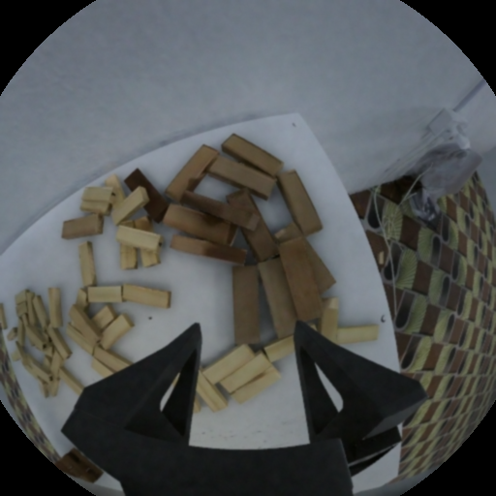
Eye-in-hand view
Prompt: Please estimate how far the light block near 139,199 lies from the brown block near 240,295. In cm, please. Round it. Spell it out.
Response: Thirteen centimetres

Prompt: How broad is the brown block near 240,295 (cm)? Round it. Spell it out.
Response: Two centimetres

